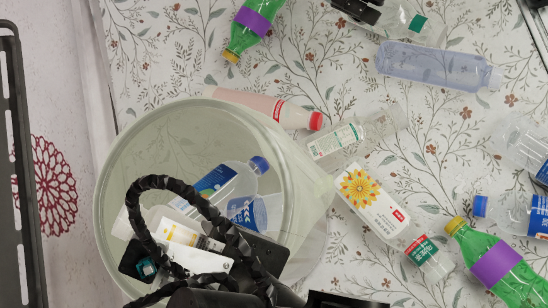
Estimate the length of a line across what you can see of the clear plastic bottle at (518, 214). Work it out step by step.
Real size ≈ 5.8 cm
Endpoints: (515, 234), (522, 191)
Size in the image = √((522 - 515)² + (234 - 191)²) = 44 px
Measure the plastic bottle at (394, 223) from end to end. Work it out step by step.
Real size ≈ 18.7 cm
Endpoints: (341, 166), (435, 266)
Size in the image = √((435 - 341)² + (266 - 166)²) = 137 px
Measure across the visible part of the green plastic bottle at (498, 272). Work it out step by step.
Real size ≈ 6.1 cm
Endpoints: (485, 286), (517, 253)
Size in the image = √((517 - 485)² + (286 - 253)²) = 46 px
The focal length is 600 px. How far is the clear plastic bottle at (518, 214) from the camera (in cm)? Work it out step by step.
Distance from the camera = focal length · real size / size in the image = 600 · 5.8 / 44 = 79.1 cm
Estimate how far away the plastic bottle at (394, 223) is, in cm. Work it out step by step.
Distance from the camera = focal length · real size / size in the image = 600 · 18.7 / 137 = 81.9 cm
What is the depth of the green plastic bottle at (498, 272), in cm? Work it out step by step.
Distance from the camera = focal length · real size / size in the image = 600 · 6.1 / 46 = 79.6 cm
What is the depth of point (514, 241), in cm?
82.9
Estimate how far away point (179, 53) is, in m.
1.119
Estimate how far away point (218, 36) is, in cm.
109.5
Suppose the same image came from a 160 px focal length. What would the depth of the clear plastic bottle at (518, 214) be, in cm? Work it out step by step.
Distance from the camera = focal length · real size / size in the image = 160 · 5.8 / 44 = 21.1 cm
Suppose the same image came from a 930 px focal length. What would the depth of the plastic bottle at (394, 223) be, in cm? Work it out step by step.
Distance from the camera = focal length · real size / size in the image = 930 · 18.7 / 137 = 126.9 cm
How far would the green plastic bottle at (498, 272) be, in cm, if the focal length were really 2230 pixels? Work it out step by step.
Distance from the camera = focal length · real size / size in the image = 2230 · 6.1 / 46 = 295.7 cm
